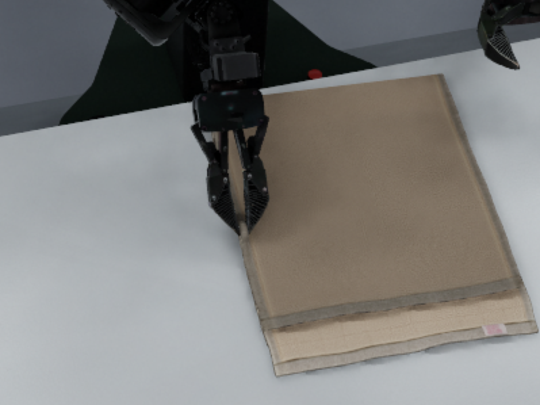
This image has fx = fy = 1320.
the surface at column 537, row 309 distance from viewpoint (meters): 1.59
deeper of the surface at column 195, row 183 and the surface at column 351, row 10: surface at column 351, row 10
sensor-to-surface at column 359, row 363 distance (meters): 1.54
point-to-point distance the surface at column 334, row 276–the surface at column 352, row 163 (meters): 0.18
